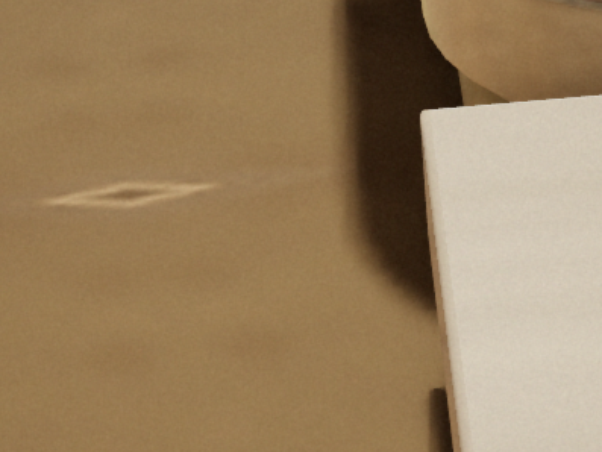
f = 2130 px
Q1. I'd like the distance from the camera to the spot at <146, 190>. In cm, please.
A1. 30.6 centimetres

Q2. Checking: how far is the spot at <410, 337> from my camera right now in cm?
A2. 27.2 centimetres

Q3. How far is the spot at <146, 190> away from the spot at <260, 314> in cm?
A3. 3.6 centimetres

